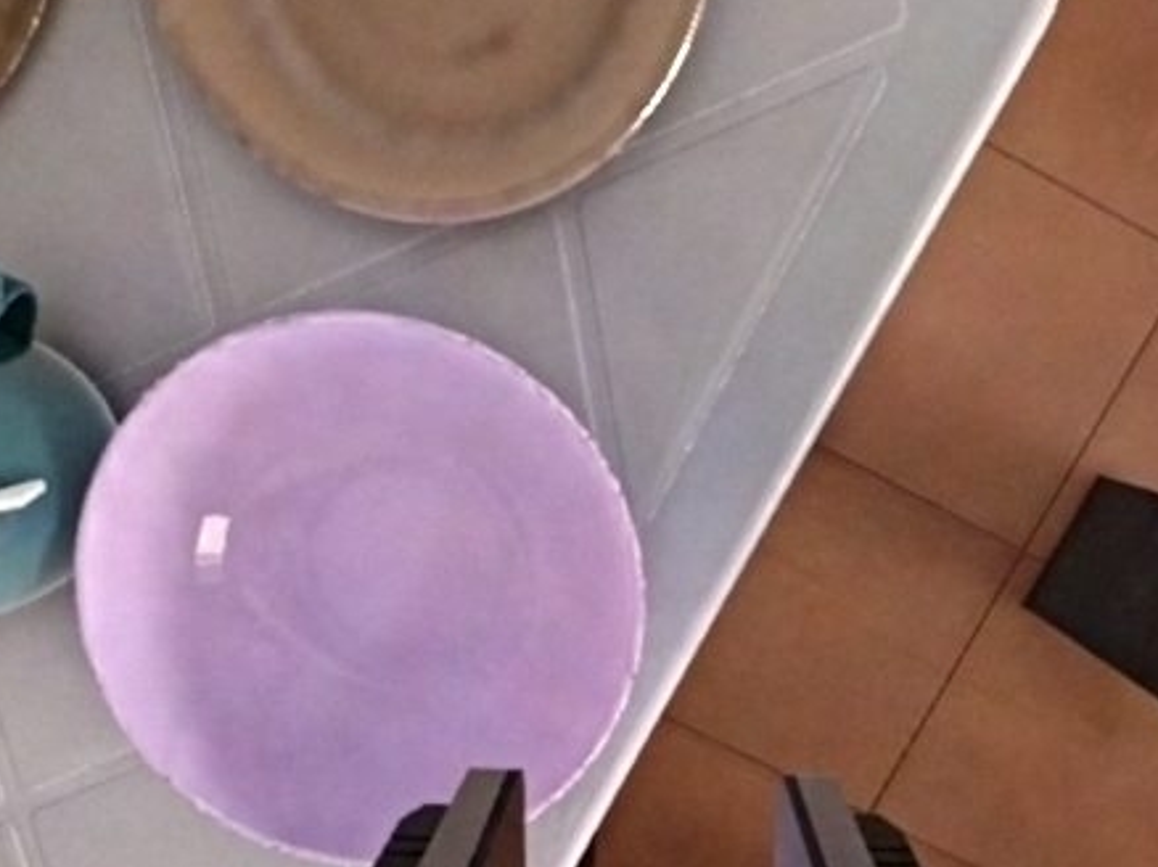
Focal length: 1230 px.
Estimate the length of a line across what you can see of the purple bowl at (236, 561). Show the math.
Real span ≈ 15.2 cm
Opposite edges: (87, 654), (626, 508)
Span in pixels = √((626 - 87)² + (654 - 508)²) = 558 px
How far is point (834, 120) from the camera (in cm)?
36.0
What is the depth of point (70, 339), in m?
0.376
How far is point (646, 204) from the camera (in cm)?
36.6
